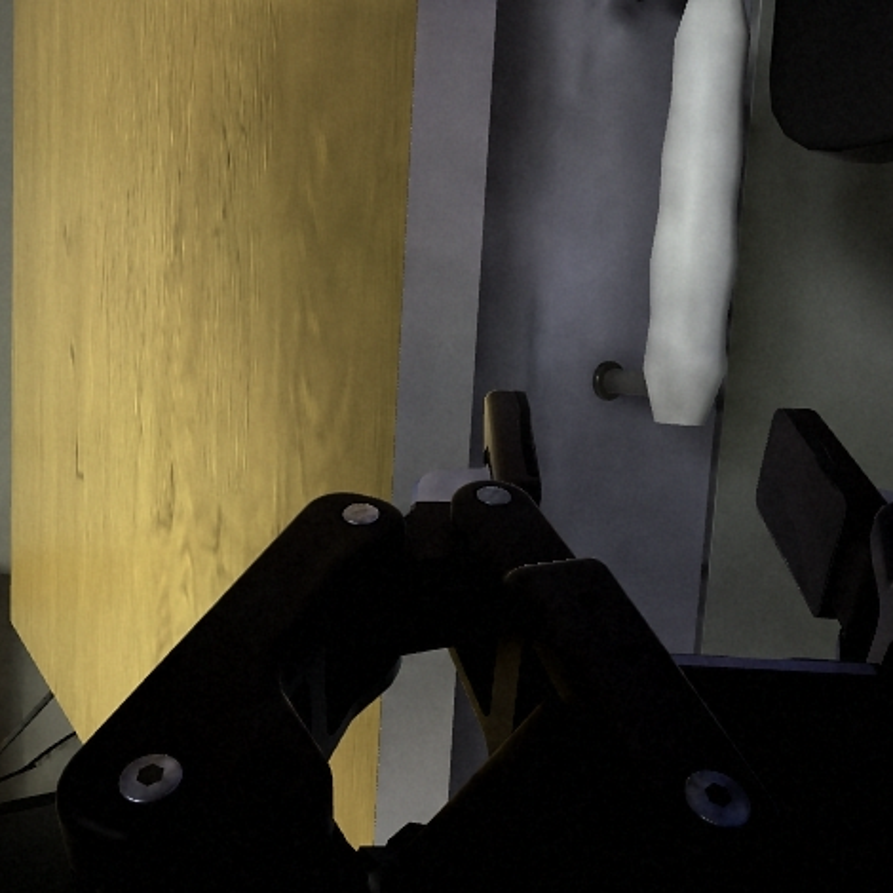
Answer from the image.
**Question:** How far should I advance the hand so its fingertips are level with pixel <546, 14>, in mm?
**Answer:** roughly 161 mm

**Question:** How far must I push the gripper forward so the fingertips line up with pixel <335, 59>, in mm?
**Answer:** roughly 139 mm

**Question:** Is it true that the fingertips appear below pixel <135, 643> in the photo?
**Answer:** no

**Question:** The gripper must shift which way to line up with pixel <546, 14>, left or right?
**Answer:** left

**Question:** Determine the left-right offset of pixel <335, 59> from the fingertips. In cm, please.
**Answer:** left 7.5 cm

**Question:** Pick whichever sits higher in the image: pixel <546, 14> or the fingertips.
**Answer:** pixel <546, 14>

